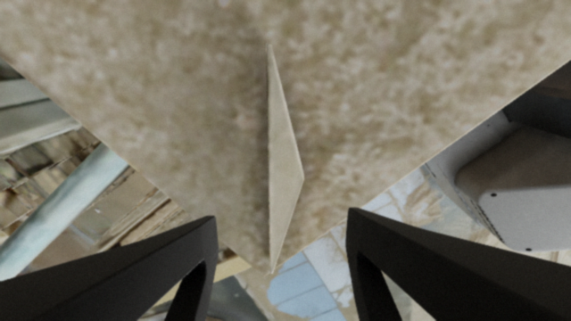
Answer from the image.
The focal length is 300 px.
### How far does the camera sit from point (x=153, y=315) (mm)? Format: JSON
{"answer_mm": 1193}

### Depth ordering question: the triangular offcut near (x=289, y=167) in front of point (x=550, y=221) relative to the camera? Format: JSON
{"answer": true}

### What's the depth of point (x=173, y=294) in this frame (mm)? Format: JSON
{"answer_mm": 1139}

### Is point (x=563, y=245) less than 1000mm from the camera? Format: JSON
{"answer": true}

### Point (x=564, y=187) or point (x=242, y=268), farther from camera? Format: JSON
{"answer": "point (x=242, y=268)"}

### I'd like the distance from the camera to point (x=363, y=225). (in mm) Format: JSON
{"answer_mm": 75}

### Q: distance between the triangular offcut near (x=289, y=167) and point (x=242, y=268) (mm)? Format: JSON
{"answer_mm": 1057}

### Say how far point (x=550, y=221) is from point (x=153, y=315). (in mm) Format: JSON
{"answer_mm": 1304}

